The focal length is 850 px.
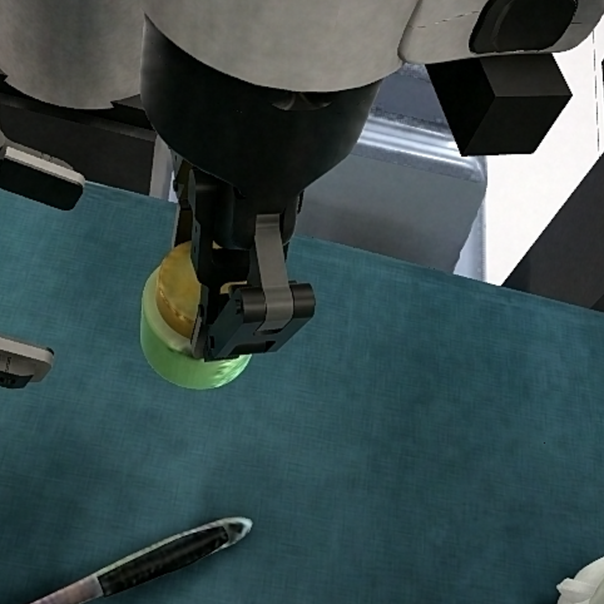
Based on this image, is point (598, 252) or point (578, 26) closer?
point (578, 26)

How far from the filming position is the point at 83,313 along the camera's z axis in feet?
1.687

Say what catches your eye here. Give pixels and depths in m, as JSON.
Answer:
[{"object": "ladle", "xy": [82, 590], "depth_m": 0.410}]

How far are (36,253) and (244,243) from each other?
0.287 metres

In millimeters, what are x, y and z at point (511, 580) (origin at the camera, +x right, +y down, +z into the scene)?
(119, 159, 484)

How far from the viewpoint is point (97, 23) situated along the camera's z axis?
54.3 cm

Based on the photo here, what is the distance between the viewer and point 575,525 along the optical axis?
0.512 meters

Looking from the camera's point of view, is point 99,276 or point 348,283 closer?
point 99,276

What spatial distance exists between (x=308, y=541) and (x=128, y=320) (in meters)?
0.171

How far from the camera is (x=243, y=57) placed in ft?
0.710

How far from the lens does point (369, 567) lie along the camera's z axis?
470 millimetres

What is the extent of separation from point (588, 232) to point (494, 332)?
0.211 meters

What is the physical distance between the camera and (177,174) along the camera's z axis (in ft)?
1.103

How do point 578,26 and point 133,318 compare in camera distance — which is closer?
point 578,26

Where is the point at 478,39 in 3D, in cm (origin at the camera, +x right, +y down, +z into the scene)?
(4.7, -7.1, 23.7)

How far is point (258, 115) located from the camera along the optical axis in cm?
24.1

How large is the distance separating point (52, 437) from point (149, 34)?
0.935 ft

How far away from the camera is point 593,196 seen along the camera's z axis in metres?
0.743
